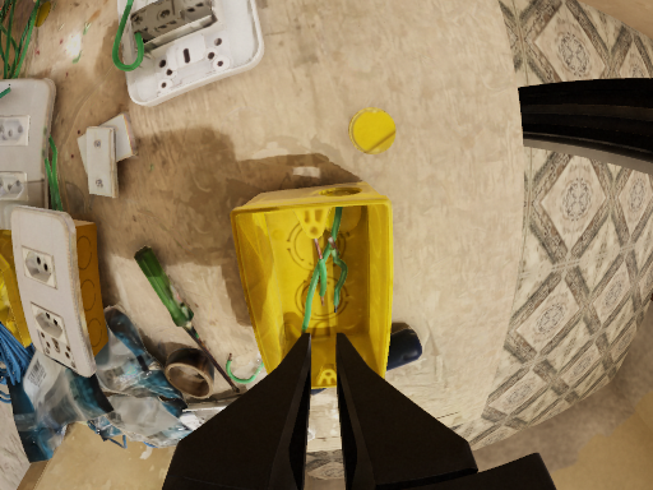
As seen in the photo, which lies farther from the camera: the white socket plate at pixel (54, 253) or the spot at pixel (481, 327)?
The spot at pixel (481, 327)
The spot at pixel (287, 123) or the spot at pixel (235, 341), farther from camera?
The spot at pixel (235, 341)
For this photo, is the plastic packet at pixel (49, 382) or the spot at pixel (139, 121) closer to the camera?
The spot at pixel (139, 121)
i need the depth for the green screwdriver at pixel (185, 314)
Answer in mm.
Roughly 171 millimetres
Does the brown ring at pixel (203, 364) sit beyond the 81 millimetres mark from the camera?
Yes
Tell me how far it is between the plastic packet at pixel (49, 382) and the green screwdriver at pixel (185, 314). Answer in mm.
Roughly 213 millimetres
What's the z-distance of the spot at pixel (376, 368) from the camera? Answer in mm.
Roughly 156 millimetres
